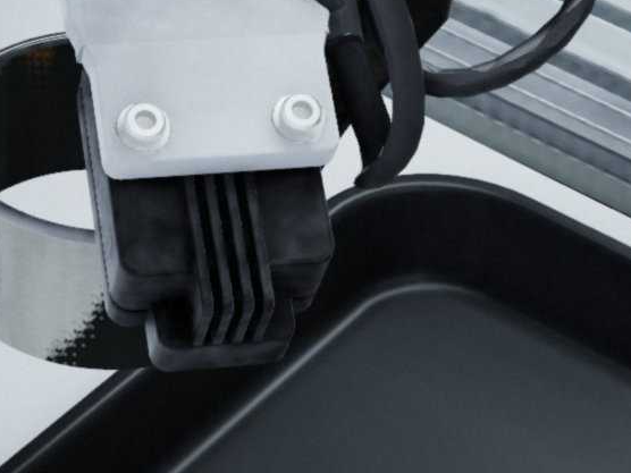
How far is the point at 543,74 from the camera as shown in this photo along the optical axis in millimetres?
715

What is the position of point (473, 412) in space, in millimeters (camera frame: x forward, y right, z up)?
(613, 39, -43)

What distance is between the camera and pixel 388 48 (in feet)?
1.270

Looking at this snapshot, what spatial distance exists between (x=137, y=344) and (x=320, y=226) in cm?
10.7

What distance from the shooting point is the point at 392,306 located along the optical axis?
2.102ft

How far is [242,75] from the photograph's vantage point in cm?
39.5

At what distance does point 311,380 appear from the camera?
616 millimetres

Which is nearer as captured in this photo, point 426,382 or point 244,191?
point 244,191

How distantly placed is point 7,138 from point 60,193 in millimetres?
137

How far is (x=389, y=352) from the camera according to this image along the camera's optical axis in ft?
2.057

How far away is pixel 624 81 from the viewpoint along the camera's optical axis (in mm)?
713

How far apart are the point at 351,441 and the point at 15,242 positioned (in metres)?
0.144

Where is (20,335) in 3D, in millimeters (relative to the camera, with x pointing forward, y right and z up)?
(497, -58, -20)

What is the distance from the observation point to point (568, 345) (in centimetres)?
63.5

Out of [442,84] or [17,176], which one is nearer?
[442,84]

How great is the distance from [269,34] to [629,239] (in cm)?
29.0

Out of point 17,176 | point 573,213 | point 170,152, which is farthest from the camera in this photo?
point 573,213

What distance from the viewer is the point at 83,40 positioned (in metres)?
0.393

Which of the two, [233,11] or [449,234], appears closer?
[233,11]

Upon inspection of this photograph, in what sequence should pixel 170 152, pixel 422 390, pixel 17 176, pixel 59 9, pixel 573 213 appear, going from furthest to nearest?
pixel 59 9, pixel 573 213, pixel 422 390, pixel 17 176, pixel 170 152

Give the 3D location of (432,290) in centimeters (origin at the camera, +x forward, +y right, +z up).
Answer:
(64.7, 3.0, -1.4)

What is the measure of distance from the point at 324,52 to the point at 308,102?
0.013 m

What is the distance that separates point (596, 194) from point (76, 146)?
217mm
